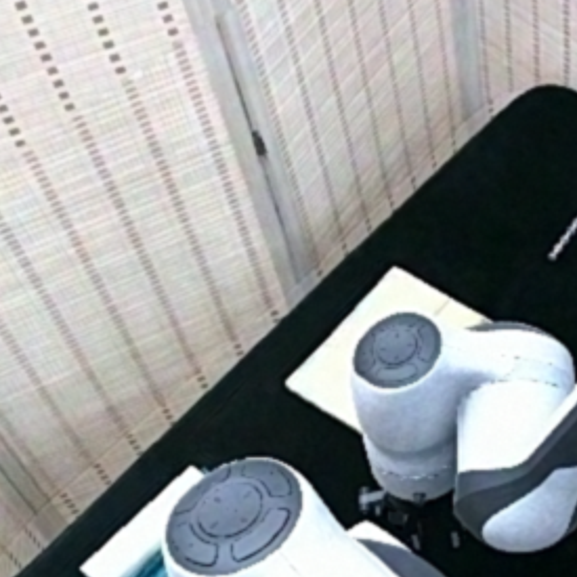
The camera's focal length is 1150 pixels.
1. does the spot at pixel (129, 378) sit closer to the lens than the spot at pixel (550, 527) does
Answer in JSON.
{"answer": false}
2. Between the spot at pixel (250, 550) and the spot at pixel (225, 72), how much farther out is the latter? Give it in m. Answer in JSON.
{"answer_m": 0.89}
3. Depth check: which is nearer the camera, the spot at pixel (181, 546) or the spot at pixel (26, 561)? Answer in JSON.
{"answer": "spot at pixel (181, 546)"}
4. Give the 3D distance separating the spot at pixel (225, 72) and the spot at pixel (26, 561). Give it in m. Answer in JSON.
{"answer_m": 0.86}
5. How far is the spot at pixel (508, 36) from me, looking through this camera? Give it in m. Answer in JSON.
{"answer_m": 1.91}
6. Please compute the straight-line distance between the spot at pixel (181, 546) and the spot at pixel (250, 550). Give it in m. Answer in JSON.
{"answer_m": 0.04}
